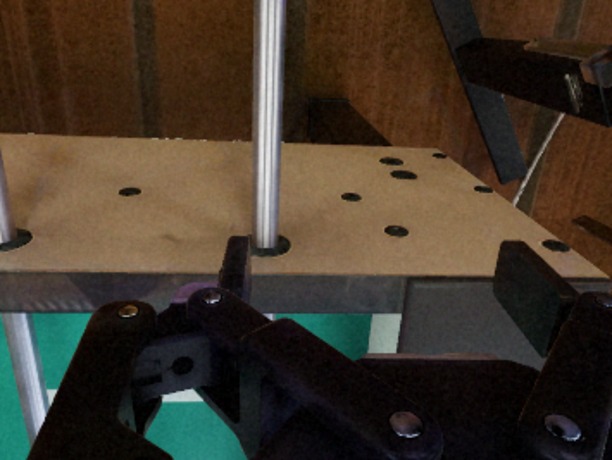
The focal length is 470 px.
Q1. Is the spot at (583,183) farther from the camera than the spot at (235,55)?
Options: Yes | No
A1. Yes

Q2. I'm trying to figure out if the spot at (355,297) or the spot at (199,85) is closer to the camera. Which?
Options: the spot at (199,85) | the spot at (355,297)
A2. the spot at (355,297)

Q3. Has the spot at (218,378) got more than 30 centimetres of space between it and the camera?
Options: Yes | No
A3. No

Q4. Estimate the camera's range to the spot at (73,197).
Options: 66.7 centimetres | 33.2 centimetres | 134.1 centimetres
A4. 33.2 centimetres

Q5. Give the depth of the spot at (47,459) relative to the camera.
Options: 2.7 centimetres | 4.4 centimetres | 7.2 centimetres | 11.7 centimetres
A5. 7.2 centimetres

